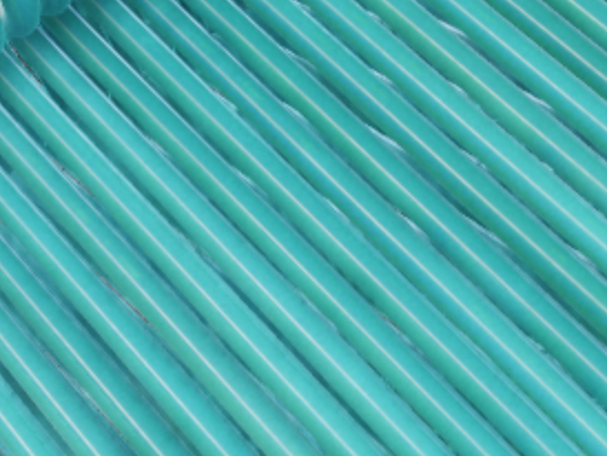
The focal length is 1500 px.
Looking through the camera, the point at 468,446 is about 268 mm away.
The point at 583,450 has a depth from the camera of 267 mm.
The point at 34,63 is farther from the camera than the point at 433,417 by 59 mm.
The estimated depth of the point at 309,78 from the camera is 316 mm.
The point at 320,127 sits 312 mm from the camera.
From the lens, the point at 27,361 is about 289 mm away.
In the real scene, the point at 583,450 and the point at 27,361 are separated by 107 mm, point to point.
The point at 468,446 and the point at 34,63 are 133 mm apart.
